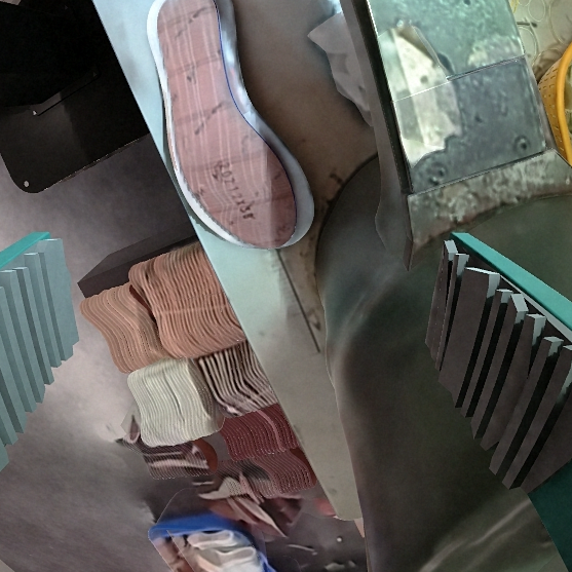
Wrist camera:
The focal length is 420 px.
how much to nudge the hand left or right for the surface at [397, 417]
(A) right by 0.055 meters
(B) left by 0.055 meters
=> (A) right by 0.055 meters
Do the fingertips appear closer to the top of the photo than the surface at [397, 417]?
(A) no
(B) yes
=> (B) yes
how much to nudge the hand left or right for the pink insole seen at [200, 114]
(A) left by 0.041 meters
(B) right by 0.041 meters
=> (A) left by 0.041 meters
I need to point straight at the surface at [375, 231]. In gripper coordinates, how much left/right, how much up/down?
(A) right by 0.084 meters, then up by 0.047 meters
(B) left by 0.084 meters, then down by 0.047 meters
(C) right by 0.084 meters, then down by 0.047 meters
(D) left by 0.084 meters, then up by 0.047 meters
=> (C) right by 0.084 meters, then down by 0.047 meters
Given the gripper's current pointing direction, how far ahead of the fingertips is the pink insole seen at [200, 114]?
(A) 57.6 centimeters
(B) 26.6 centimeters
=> (B) 26.6 centimeters
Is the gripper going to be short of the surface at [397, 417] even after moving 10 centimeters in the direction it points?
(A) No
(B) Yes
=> (A) No
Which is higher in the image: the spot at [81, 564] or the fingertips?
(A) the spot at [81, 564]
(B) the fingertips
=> (B) the fingertips
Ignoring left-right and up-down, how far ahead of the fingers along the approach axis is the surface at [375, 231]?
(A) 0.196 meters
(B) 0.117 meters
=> (A) 0.196 meters
